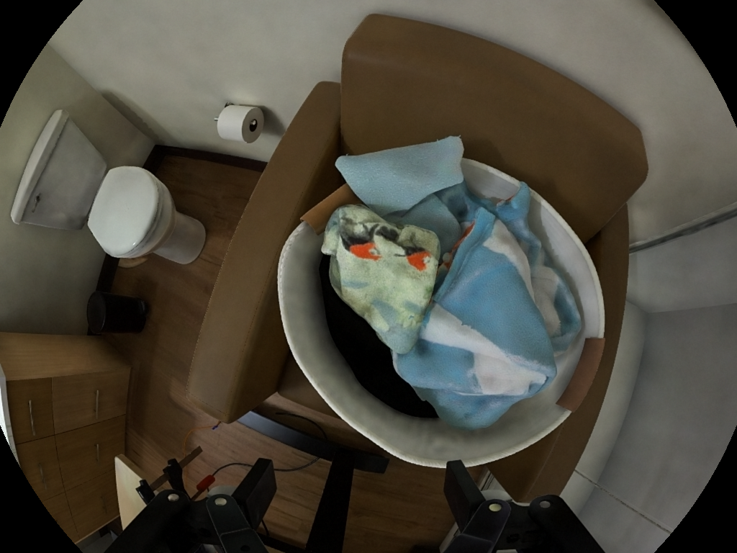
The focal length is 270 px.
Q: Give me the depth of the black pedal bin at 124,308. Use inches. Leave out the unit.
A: 37.5
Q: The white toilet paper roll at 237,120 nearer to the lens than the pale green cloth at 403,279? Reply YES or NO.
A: NO.
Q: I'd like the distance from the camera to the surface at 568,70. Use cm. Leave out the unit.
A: 28.5
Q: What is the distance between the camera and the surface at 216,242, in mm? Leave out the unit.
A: 1157
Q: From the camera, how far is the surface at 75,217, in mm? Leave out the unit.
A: 717
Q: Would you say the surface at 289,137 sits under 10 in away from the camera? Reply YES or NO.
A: NO.
